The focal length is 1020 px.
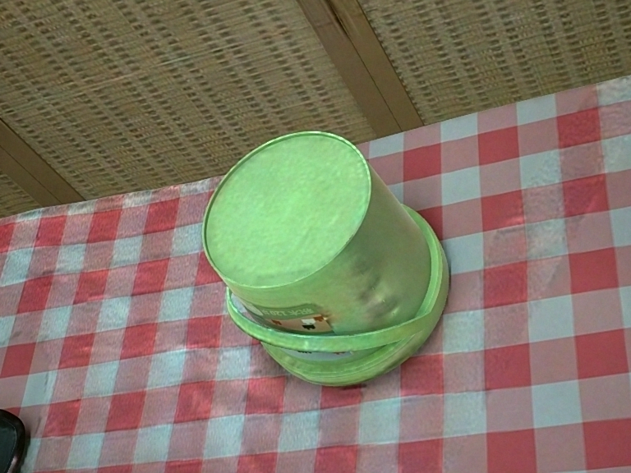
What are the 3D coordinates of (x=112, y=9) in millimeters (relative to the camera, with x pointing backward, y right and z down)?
(-1149, -228, -255)

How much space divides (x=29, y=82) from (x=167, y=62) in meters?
0.181

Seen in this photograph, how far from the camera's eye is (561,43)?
1.160m

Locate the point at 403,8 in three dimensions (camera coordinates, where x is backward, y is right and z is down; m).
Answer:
(-1.127, 0.096, -0.251)

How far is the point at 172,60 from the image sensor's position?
1.213 metres

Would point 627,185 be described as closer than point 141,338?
Yes

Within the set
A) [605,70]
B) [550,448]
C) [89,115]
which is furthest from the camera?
[89,115]

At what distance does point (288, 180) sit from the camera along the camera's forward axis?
0.678 metres

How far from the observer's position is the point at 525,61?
3.892 ft

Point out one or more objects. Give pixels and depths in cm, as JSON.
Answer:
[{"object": "green plastic bucket", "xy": [279, 233], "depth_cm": 65.6}]

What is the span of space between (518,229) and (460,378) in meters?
0.119

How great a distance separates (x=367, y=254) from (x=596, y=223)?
171 mm

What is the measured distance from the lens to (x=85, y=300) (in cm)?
86.4

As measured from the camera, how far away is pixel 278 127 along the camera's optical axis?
4.289 feet

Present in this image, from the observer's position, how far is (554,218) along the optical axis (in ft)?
2.348

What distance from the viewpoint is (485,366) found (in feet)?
2.218

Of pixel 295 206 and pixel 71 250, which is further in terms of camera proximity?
pixel 71 250

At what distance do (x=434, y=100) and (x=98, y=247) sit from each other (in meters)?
0.521
